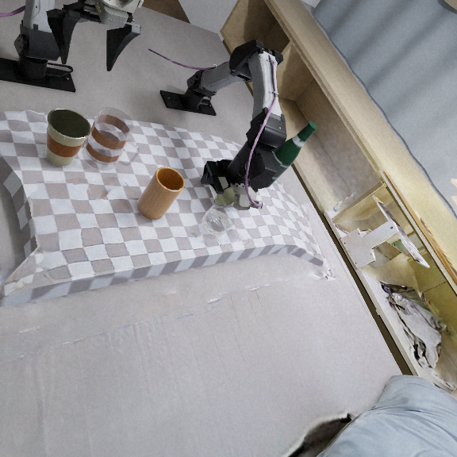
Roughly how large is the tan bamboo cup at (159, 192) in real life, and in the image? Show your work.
Physical size ≈ 13.7 cm
Opposite edges: (143, 216), (176, 170)
Size in pixels = sqrt((176 - 143)^2 + (216 - 170)^2) = 57 px
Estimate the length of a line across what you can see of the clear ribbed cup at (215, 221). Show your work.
Physical size ≈ 9.5 cm
Opposite edges: (203, 235), (228, 209)
Size in pixels = sqrt((228 - 203)^2 + (235 - 209)^2) = 36 px
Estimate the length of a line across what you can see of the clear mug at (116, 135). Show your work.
Physical size ≈ 14.5 cm
Opposite edges: (103, 170), (125, 113)
Size in pixels = sqrt((125 - 103)^2 + (170 - 113)^2) = 61 px
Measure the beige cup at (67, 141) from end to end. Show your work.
Physical size ≈ 12.3 cm
Opposite edges: (66, 165), (70, 109)
Size in pixels = sqrt((70 - 66)^2 + (165 - 109)^2) = 56 px
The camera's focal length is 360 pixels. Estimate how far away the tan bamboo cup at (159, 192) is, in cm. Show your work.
Distance from the camera = focal length * physical size / size in pixels = 360 * 13.7 / 57 = 86.5 cm
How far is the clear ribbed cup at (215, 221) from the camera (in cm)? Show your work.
Distance from the camera = focal length * physical size / size in pixels = 360 * 9.5 / 36 = 95.0 cm
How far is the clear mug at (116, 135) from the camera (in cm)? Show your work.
Distance from the camera = focal length * physical size / size in pixels = 360 * 14.5 / 61 = 85.6 cm
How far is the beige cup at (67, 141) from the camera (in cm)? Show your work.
Distance from the camera = focal length * physical size / size in pixels = 360 * 12.3 / 56 = 79.1 cm
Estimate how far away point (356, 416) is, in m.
0.976
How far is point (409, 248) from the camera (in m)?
1.171
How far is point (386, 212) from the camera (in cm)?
121.9
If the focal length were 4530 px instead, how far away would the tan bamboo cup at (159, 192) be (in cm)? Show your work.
Distance from the camera = focal length * physical size / size in pixels = 4530 * 13.7 / 57 = 1088.8 cm
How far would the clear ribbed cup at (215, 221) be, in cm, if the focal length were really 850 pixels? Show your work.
Distance from the camera = focal length * physical size / size in pixels = 850 * 9.5 / 36 = 224.3 cm
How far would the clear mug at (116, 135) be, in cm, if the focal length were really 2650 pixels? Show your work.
Distance from the camera = focal length * physical size / size in pixels = 2650 * 14.5 / 61 = 629.9 cm
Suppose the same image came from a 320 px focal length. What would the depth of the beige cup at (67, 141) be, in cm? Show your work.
Distance from the camera = focal length * physical size / size in pixels = 320 * 12.3 / 56 = 70.3 cm
